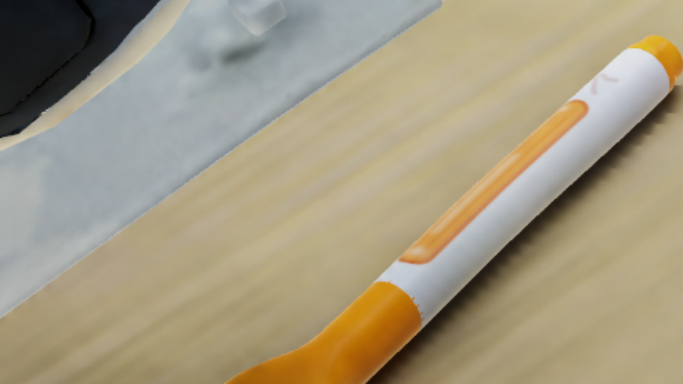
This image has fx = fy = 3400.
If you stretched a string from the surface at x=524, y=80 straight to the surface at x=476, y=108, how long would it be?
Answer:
About 0.4 in
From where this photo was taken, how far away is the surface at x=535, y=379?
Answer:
About 20.4 in
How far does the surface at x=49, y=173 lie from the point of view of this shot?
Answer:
About 18.7 in
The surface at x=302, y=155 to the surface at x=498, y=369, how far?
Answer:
About 2.6 in
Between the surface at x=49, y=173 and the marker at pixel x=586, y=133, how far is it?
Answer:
About 4.4 in
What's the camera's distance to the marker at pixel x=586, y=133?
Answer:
About 21.7 in
